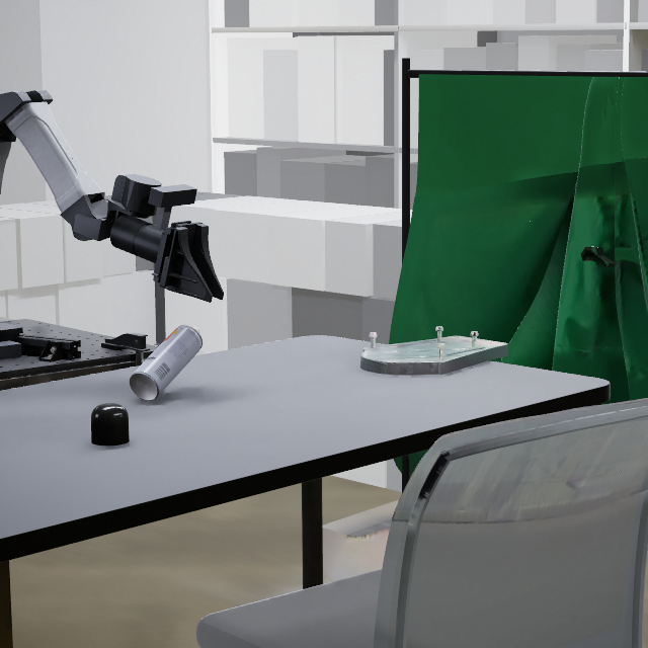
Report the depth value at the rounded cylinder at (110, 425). 2.39 metres
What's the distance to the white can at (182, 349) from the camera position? 2.73 metres
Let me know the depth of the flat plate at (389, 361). 2.88 metres
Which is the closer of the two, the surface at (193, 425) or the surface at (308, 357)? the surface at (193, 425)
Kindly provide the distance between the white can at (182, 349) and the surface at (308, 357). 0.37 metres
